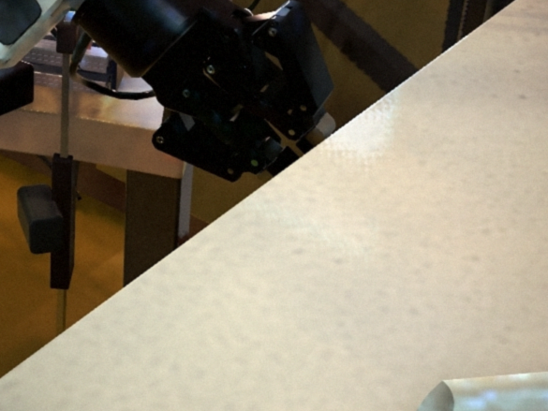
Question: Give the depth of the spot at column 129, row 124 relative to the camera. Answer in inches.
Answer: The spot at column 129, row 124 sits about 37.0 in away.

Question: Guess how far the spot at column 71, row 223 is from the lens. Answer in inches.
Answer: Around 39.3 in.

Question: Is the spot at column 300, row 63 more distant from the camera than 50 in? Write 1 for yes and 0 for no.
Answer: 0

